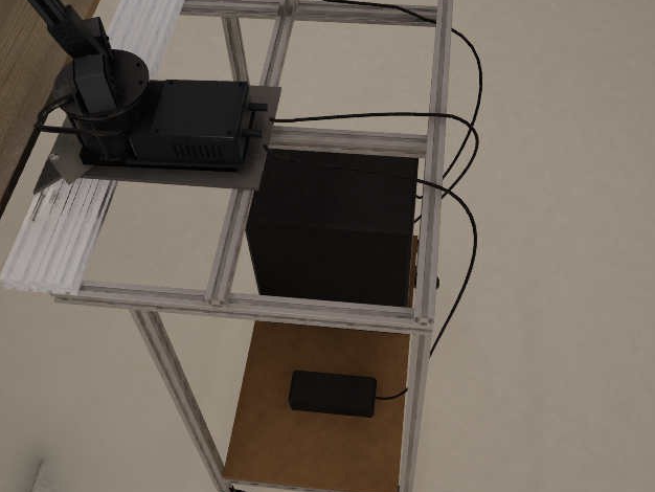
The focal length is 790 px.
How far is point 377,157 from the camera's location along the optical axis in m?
1.213

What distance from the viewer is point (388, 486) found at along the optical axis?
47.90 inches

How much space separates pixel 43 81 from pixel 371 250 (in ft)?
1.663

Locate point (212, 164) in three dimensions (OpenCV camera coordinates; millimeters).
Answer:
(-126, -89, 865)

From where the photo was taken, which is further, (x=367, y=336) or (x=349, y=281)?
(x=367, y=336)

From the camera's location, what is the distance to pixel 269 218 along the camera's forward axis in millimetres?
1153

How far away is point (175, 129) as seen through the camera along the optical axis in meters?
0.846

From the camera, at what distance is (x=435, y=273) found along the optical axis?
79.4 centimetres

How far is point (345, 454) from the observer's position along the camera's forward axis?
49.19 inches

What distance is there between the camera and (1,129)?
3.070ft

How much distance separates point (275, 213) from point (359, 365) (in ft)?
1.107

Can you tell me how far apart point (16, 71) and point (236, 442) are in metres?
0.650

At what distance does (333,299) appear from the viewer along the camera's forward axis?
1.302 meters

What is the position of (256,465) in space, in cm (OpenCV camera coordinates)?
(-11.2, 34.8, 124.6)

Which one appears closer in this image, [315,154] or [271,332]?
[315,154]

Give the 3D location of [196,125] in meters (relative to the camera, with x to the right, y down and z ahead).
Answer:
(-0.141, -0.130, 0.848)

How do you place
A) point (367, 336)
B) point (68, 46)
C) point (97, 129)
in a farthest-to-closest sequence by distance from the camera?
point (367, 336), point (97, 129), point (68, 46)

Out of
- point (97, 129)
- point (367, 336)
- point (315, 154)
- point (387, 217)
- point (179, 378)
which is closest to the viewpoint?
point (97, 129)

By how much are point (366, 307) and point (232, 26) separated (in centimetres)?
52.2

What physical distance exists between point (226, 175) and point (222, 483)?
1.986ft

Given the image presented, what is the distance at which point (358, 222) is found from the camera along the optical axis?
44.92 inches

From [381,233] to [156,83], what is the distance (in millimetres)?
401

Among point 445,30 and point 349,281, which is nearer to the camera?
point 445,30
